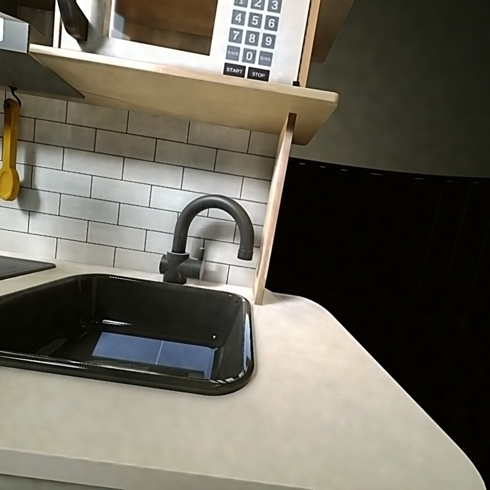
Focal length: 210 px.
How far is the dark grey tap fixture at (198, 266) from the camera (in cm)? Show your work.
Real size: about 4.9 cm
Opposite edges: (196, 279), (202, 248)
Apparent size = sqrt((202 - 196)^2 + (279 - 248)^2) = 32 px
Distance = focal length * real size / apparent size = 210 * 4.9 / 32 = 32.2 cm
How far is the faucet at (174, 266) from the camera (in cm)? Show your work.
Real size: about 5.0 cm
Opposite edges: (159, 264), (192, 269)
Apparent size = sqrt((192 - 159)^2 + (269 - 264)^2) = 33 px
Distance = focal length * real size / apparent size = 210 * 5.0 / 33 = 31.8 cm
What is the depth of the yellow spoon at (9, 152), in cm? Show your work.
Real size: about 15.0 cm
Opposite edges: (9, 200), (10, 98)
Apparent size = sqrt((10 - 9)^2 + (200 - 98)^2) = 102 px
Distance = focal length * real size / apparent size = 210 * 15.0 / 102 = 30.9 cm
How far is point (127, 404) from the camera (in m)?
0.112
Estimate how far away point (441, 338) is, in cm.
103.1
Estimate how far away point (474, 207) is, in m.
0.969
